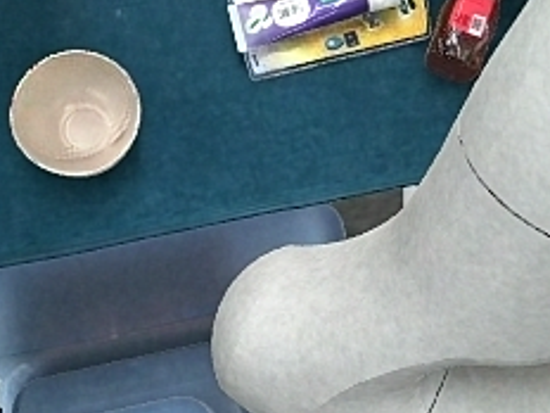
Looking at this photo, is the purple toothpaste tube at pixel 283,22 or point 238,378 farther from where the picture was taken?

It would be the purple toothpaste tube at pixel 283,22.

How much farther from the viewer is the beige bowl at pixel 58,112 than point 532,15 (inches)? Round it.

The beige bowl at pixel 58,112 is farther by 23 inches.

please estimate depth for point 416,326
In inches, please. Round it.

Its depth is about 18 inches.

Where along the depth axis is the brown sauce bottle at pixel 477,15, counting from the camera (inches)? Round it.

The brown sauce bottle at pixel 477,15 sits about 37 inches away.

